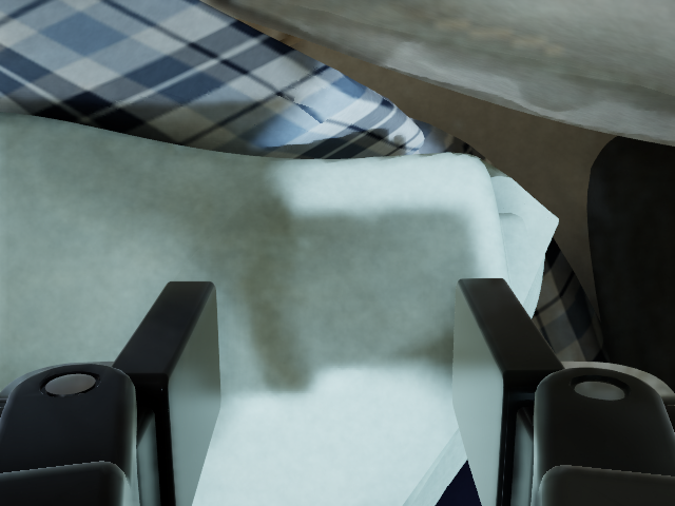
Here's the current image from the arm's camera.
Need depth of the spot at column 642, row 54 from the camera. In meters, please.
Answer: 0.100 m
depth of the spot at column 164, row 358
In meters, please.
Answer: 0.089 m
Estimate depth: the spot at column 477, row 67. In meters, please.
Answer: 0.154 m
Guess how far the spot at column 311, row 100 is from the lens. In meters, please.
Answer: 0.178 m
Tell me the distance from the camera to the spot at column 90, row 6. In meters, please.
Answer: 0.145 m
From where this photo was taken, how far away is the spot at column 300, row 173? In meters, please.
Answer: 0.160 m
